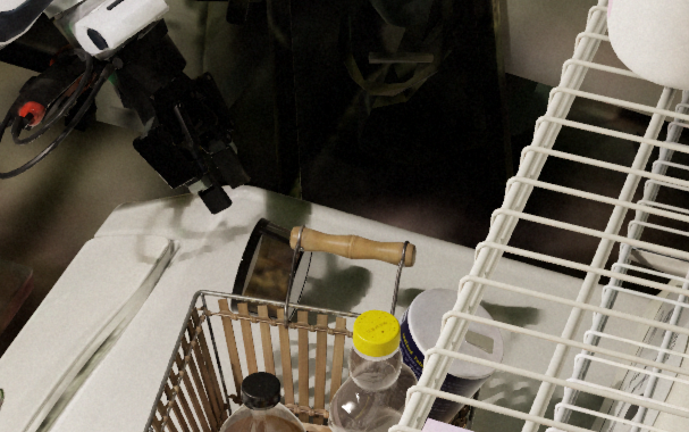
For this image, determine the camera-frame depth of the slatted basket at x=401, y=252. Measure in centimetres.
About 186 cm.
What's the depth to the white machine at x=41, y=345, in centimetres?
Approximately 203 cm.
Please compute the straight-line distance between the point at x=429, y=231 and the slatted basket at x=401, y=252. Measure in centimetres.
Close to 158 cm.
